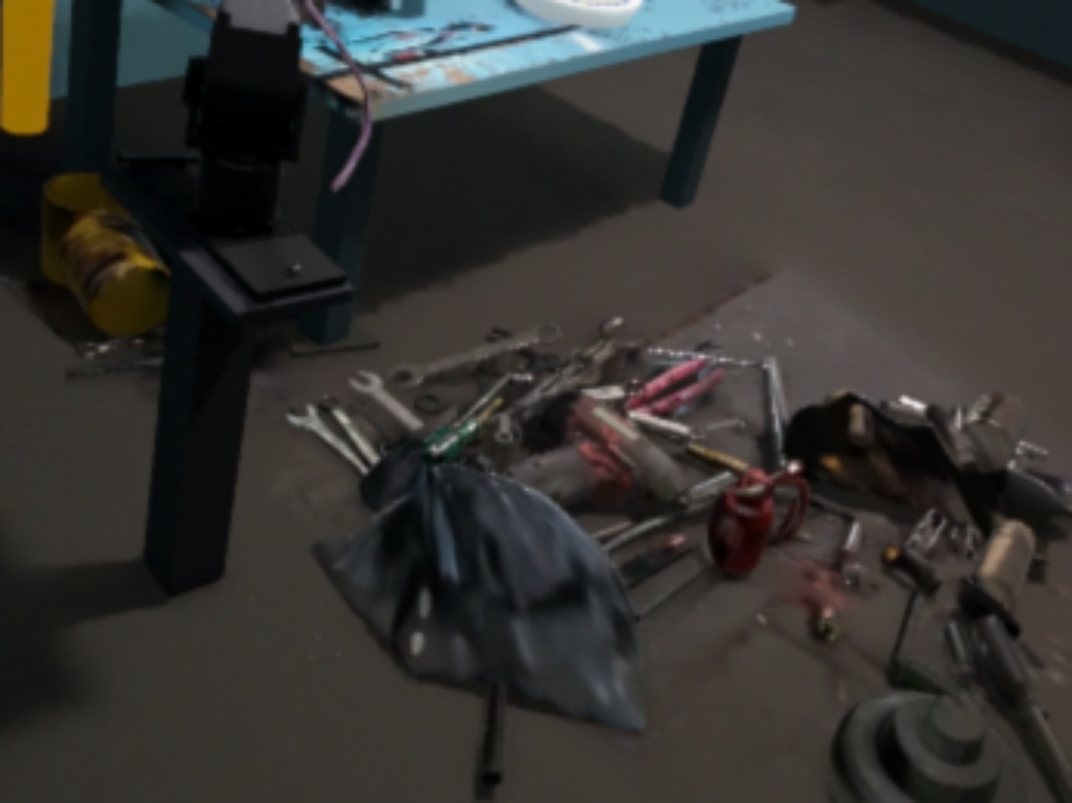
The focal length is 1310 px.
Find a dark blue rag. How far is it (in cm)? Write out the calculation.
Location: (443, 542)
Opposite edges: (322, 540), (636, 621)
Apparent span = sqrt((636 - 322)^2 + (621 - 540)^2) = 324 px
Actual span: about 31.1 cm
Depth = focal length * actual span / apparent span = 1310 * 31.1 / 324 = 125.7 cm
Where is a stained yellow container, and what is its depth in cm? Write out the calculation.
Location: (97, 267)
Opposite edges: (80, 222), (153, 327)
Apparent span = sqrt((153 - 80)^2 + (327 - 222)^2) = 128 px
Actual span: about 14.2 cm
Depth = focal length * actual span / apparent span = 1310 * 14.2 / 128 = 145.3 cm
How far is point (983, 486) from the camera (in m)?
1.507
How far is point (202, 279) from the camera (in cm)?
95.2
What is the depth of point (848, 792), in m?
1.116
